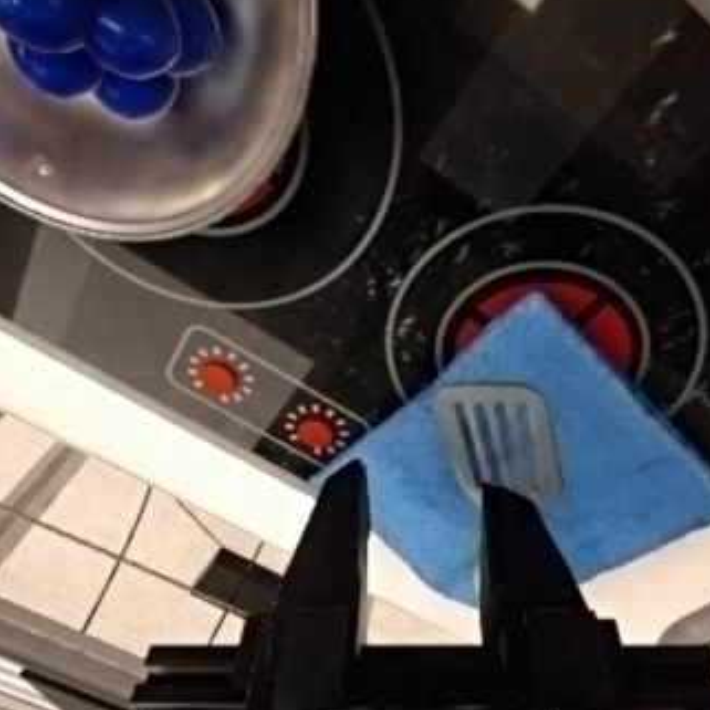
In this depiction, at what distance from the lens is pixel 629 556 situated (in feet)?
0.650

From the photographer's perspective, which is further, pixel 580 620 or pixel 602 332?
pixel 602 332

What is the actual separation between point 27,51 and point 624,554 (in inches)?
8.48

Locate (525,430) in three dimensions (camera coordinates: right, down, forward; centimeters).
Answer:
(5.4, 2.3, 17.6)

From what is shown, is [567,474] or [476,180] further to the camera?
[567,474]

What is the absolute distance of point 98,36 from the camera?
115 millimetres

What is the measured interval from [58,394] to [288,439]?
3.38 inches

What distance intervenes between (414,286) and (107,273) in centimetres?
9.2

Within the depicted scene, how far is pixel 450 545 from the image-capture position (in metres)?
0.207

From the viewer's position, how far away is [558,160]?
137 millimetres

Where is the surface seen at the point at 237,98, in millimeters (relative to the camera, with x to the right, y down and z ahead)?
(-25, -57, 139)

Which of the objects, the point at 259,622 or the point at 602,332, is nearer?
the point at 259,622

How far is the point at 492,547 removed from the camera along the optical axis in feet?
0.364

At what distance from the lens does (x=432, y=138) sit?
14.1cm

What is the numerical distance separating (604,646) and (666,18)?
0.122 meters

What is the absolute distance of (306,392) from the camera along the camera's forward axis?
0.195m

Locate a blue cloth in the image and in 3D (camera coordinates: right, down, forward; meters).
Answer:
(651, 465), at (0.093, 0.034, 0.173)

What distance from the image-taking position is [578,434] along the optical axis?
6.73 inches
